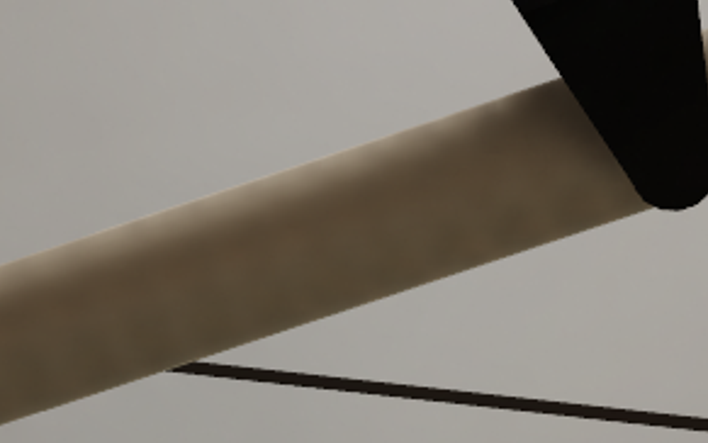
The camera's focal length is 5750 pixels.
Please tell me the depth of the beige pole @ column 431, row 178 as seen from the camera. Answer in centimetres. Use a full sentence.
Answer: The distance from the camera to the beige pole @ column 431, row 178 is 58.4 cm.
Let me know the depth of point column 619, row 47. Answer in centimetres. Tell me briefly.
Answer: The depth at point column 619, row 47 is 57.3 cm.
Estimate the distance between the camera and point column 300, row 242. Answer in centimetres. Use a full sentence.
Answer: The distance from the camera to point column 300, row 242 comes out to 58.4 cm.
